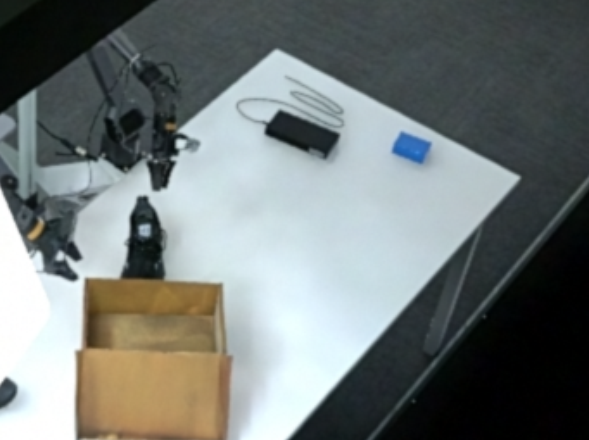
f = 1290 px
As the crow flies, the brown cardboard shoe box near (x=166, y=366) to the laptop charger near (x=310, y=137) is 0.94 metres.
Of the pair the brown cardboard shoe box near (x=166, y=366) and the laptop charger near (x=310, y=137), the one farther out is the laptop charger.
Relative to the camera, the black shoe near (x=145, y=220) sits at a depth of 3.23 metres.
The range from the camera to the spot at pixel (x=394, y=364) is 4.02 metres.
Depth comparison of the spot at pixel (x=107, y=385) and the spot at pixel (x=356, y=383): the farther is the spot at pixel (x=356, y=383).
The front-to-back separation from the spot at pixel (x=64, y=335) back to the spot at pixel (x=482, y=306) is 1.14 metres.
